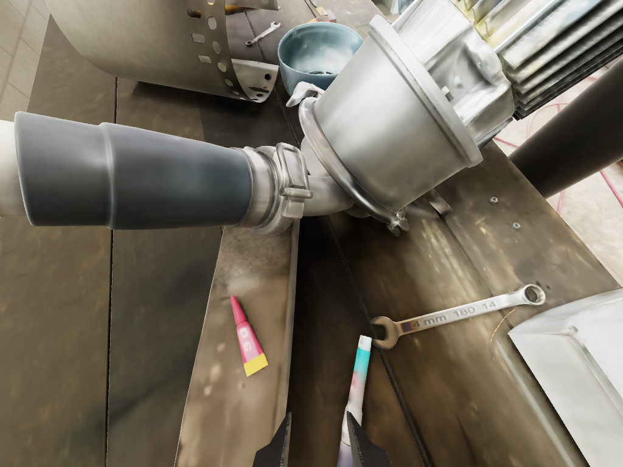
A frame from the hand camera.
Q1. Could you check if the spot at pixel (300, 415) is closer to the camera than 11 cm? Answer in JSON.
A1. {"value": false}

Q2. How far does the camera sit from the grey perforated metal cover @ (117, 48)? (Unit: centimetres) Answer in JSON.
A2. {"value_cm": 31.4}

Q3. I'd like the distance from the camera to the spot at pixel (292, 412). (Unit: centimetres) Answer in JSON.
A3. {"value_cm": 22.5}

Q4. I want to know how far the silver combination wrench @ (450, 317) is from the camera. (Unit: centimetres) Answer in JSON.
A4. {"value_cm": 25.1}

Q5. Estimate the camera's range to the spot at pixel (308, 115). (Unit: centimetres) Answer in JSON.
A5. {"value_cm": 20.5}

Q6. Estimate the distance between the camera and the spot at pixel (28, 366). (Unit: centimetres) Answer in JSON.
A6. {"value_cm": 24.7}

